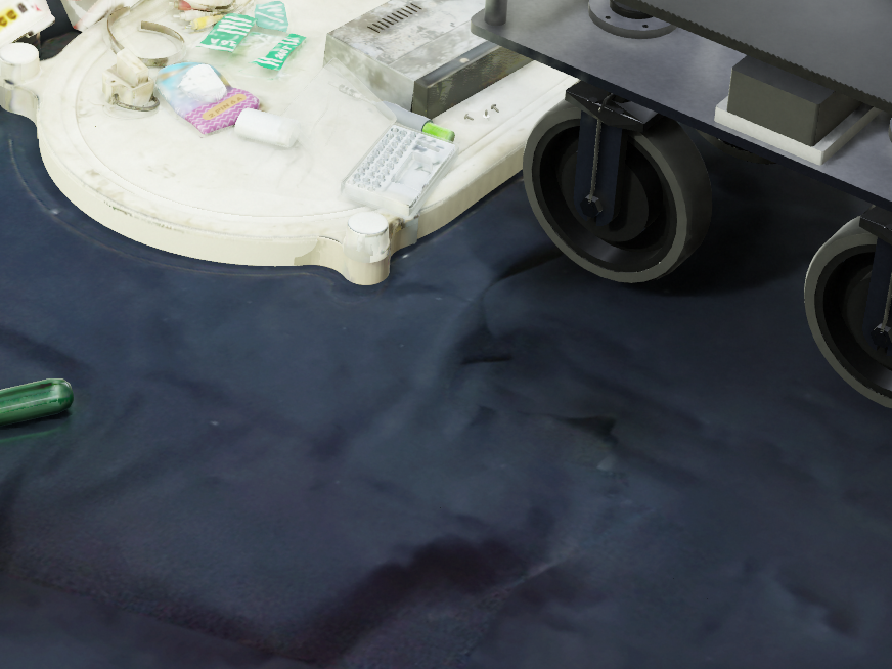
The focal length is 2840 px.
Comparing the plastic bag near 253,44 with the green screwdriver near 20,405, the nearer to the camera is the green screwdriver.
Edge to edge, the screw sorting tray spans 16 cm.
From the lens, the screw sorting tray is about 272 cm away.
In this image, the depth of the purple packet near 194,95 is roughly 282 cm.
